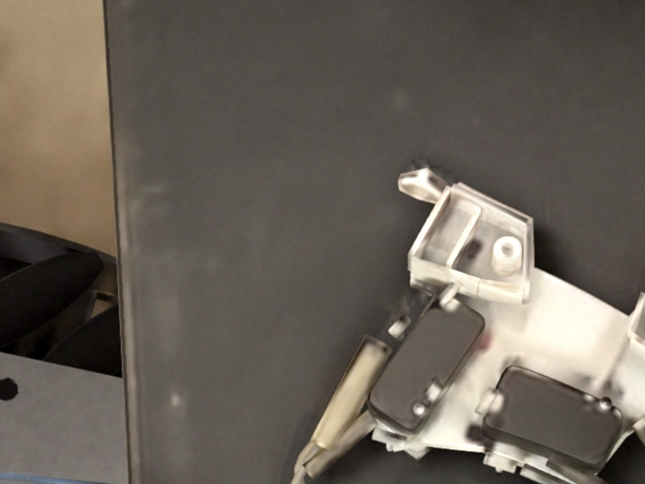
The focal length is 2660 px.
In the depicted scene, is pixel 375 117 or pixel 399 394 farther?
pixel 375 117

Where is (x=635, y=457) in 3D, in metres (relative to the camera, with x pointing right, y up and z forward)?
(0.070, -0.048, 0.601)

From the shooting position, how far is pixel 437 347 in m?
0.583

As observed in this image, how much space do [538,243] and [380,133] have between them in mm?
46

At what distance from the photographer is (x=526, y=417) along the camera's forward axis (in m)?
0.577

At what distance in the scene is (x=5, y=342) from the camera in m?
1.257

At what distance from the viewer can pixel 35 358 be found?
130.5cm

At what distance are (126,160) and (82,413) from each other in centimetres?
48.6

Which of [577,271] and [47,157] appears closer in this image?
[577,271]

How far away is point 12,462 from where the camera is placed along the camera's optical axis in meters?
1.097

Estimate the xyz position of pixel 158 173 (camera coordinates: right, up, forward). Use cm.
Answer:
(-3.9, 1.6, 62.6)

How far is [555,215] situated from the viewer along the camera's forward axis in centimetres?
61.8

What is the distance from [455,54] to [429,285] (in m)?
0.064

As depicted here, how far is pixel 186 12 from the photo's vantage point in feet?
2.090

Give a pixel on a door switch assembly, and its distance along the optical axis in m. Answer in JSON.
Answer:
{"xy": [561, 394], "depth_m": 0.578}

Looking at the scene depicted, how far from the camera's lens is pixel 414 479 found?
601 millimetres

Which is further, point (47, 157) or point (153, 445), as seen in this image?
point (47, 157)

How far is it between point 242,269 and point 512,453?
0.261 feet
